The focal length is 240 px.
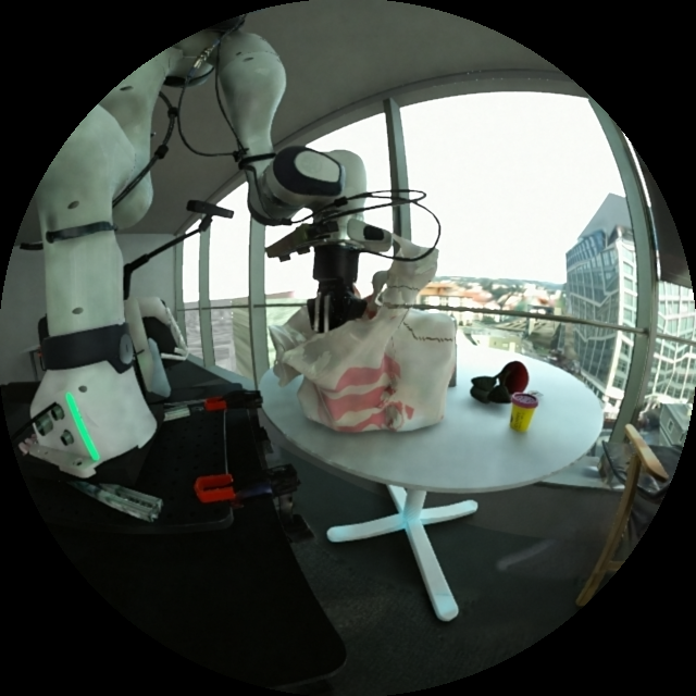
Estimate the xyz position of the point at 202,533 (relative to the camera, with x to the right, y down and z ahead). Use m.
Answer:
(-0.138, 0.176, 0.151)

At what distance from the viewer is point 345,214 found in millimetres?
208

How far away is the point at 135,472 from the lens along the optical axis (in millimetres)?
159

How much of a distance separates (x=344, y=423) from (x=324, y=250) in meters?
0.26

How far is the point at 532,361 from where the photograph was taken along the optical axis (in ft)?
2.42

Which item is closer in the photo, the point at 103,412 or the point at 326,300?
the point at 103,412

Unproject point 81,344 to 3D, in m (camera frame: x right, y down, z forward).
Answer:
(-0.260, -0.004, 0.130)

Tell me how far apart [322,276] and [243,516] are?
32.2cm

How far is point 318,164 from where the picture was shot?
0.26 meters

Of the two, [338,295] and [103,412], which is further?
[338,295]

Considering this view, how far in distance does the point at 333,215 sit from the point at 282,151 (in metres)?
0.16

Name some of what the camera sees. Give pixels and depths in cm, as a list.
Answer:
- white plastic shopping bag (356, 355): 28.4 cm

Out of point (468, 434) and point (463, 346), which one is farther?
point (463, 346)

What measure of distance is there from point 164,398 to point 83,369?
32.7 cm

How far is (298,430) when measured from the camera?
1.206ft

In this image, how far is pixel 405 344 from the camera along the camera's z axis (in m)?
0.32

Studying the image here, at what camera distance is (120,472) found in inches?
5.46

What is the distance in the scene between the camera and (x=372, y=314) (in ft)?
1.65
